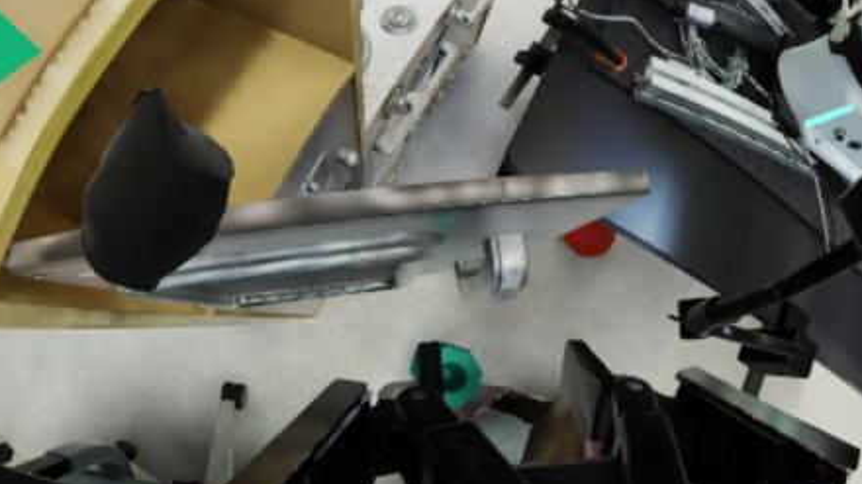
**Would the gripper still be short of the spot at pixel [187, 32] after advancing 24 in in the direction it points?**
No

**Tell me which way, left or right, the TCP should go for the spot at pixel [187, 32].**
That's left.

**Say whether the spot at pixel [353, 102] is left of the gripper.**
Yes

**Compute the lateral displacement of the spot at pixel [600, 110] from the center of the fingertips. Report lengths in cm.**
About 17.1 cm to the right, I think.

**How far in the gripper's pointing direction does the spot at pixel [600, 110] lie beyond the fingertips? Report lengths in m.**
That'd be 0.335 m.

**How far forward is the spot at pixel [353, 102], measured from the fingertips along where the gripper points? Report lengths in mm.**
354 mm more.

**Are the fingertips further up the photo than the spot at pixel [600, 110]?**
No.

